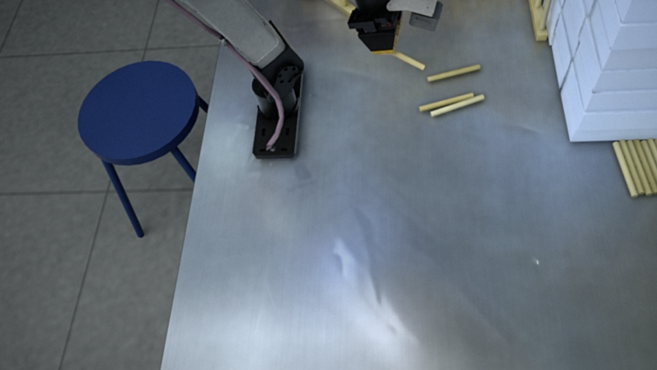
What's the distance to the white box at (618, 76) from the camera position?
721mm from the camera.
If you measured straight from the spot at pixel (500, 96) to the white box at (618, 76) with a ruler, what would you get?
The distance is about 216mm.
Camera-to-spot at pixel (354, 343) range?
Around 758mm.
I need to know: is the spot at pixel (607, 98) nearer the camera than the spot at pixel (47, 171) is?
yes
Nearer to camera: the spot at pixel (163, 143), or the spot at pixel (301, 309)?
It's the spot at pixel (301, 309).
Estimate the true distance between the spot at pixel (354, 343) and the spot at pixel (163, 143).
Around 782mm, point to point.
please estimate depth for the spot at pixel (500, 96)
I'd estimate 916mm.
